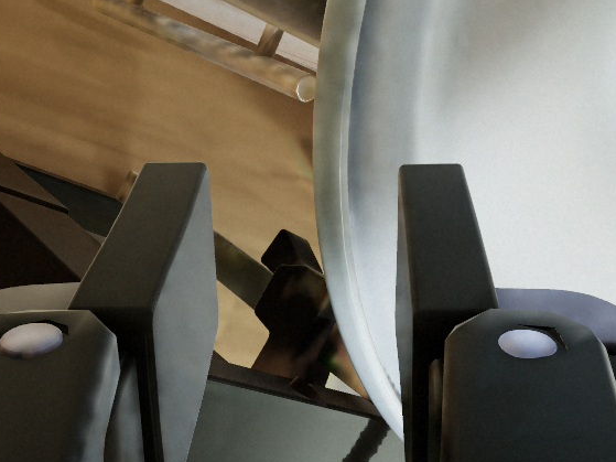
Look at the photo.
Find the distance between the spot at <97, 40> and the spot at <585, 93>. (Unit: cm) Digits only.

96.8

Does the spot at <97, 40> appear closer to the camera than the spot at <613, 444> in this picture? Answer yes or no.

no

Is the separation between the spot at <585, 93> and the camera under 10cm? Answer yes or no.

no

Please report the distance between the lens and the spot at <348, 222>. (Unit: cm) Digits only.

17.2

